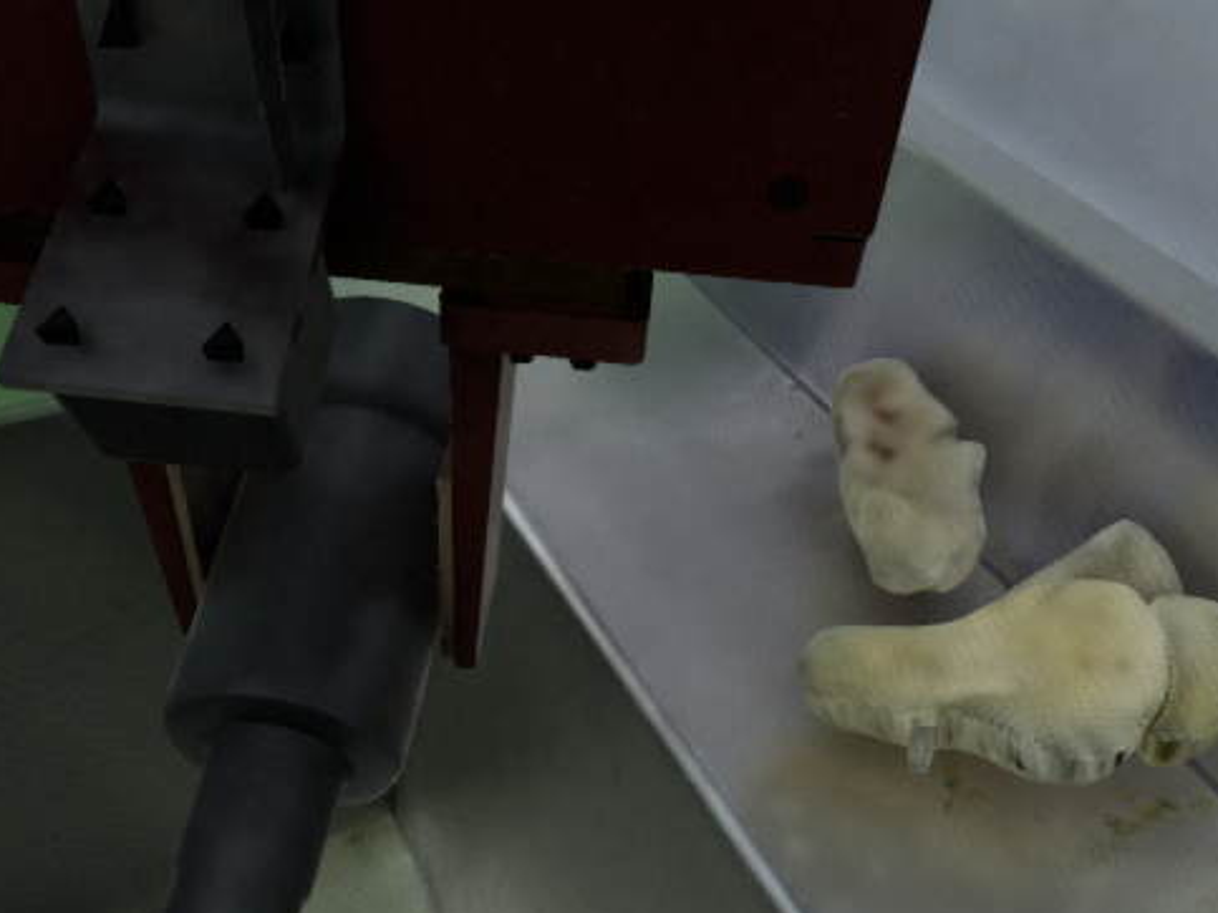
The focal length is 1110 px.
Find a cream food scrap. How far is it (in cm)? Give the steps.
Pixel: (921, 482)
Opposite edges: (840, 485), (983, 465)
Size in the image = sqrt((983 - 840)^2 + (485 - 465)^2) = 144 px
Actual size: about 3.1 cm
Depth = focal length * actual size / size in the image = 1110 * 3.1 / 144 = 23.9 cm
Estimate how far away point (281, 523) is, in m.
0.170
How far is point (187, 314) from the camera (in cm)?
10.7
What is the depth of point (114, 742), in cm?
36.0
